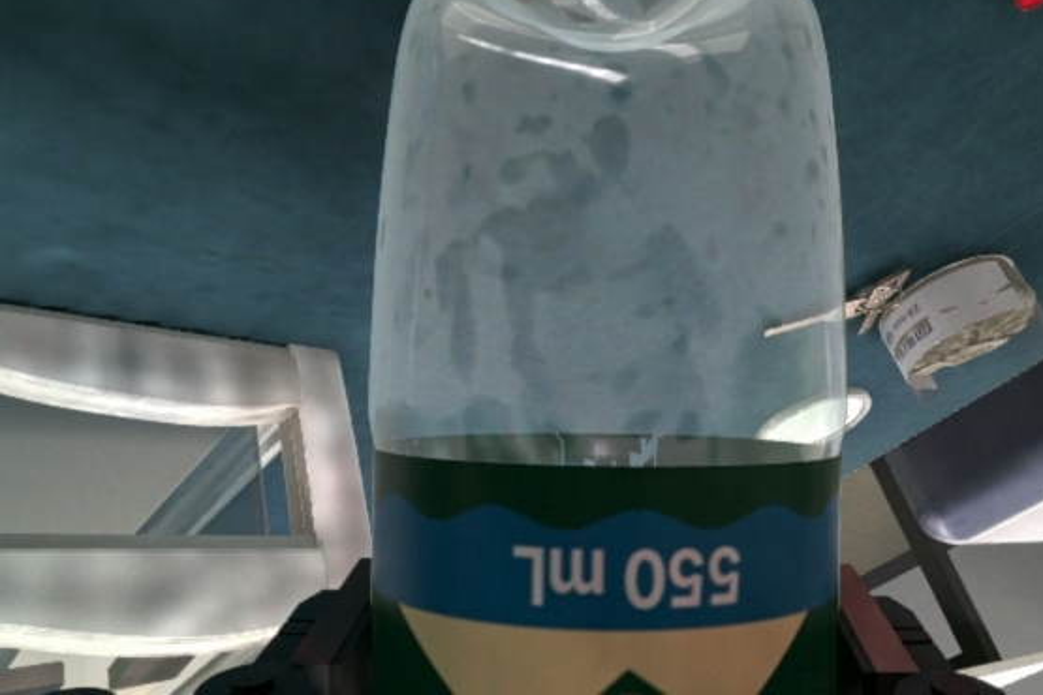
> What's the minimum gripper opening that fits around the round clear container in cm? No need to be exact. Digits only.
6
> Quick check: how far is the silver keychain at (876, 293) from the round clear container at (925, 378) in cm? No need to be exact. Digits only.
4
